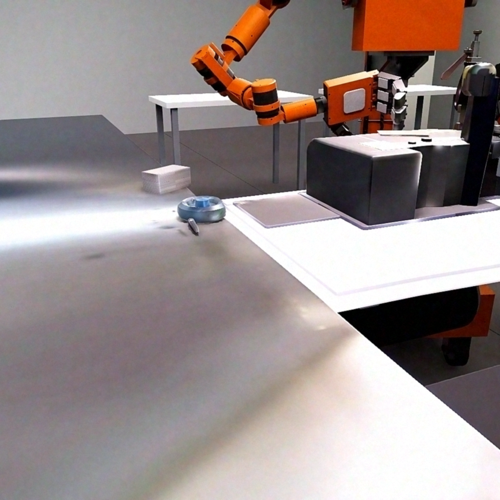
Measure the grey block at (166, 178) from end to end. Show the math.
Physical size ≈ 13.5 cm
Edges: (143, 184), (190, 174)
Size in pixels = √((190 - 143)² + (184 - 174)²) = 48 px
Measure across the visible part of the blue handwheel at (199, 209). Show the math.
Physical size ≈ 10.9 cm
Edges: (177, 209), (225, 209)
Size in pixels = 225 - 177 = 48 px
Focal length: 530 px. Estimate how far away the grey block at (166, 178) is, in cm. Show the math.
Distance from the camera = focal length × physical size / size in pixels = 530 × 13.5 / 48 = 149.1 cm
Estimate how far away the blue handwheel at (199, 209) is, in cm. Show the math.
Distance from the camera = focal length × physical size / size in pixels = 530 × 10.9 / 48 = 120.4 cm
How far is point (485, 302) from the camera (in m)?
1.696
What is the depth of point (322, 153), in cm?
114.8
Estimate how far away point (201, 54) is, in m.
1.537
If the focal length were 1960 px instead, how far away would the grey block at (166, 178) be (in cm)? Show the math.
Distance from the camera = focal length × physical size / size in pixels = 1960 × 13.5 / 48 = 551.2 cm
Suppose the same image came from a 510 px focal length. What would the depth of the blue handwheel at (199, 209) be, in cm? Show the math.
Distance from the camera = focal length × physical size / size in pixels = 510 × 10.9 / 48 = 115.8 cm
